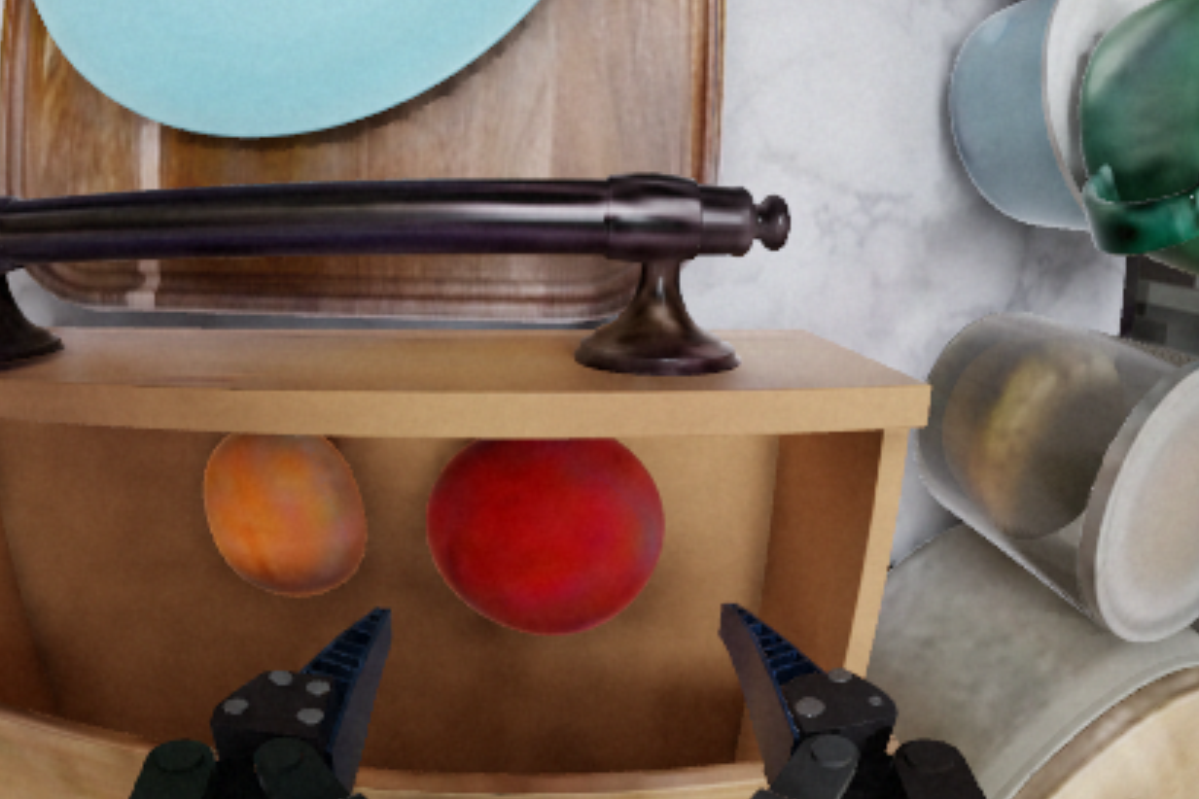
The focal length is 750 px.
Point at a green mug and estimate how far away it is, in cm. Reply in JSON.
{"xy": [1194, 129], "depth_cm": 14.8}
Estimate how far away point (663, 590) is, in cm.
29.3
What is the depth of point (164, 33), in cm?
26.2
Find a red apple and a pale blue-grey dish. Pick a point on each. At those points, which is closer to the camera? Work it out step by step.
Red apple: pixel (538, 523), depth ~ 22.7 cm
Pale blue-grey dish: pixel (996, 158), depth ~ 26.0 cm
Compare the depths: 22.7 < 26.0
Closer to the camera: red apple
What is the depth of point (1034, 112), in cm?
22.3
